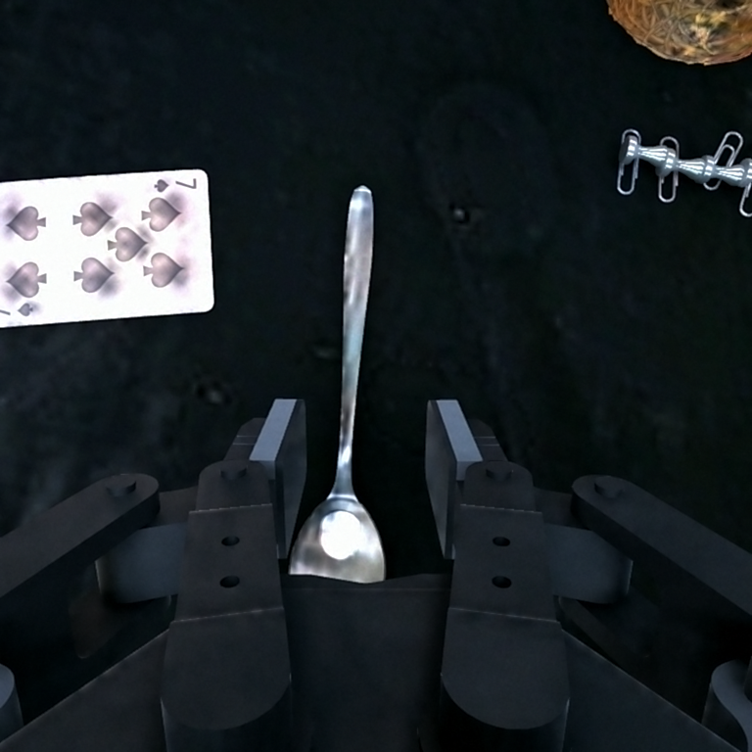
Q1. How much do the fingers need to go left or right to get in line with the silver spoon?
A1. 1.4 centimetres to the left.

Q2. Determine whether the white playing card at <48, 237> is positioned to the right of the gripper in the frame. Yes or no?
A2. No.

Q3. displacement to the point at <575, 88>, fingertip origin, gripper axes
A3. 8.5 centimetres to the right, 9.4 centimetres up, 13.9 centimetres forward.

Q4. left or right to line up w/ the point at <157, 184>?
A4. Left.

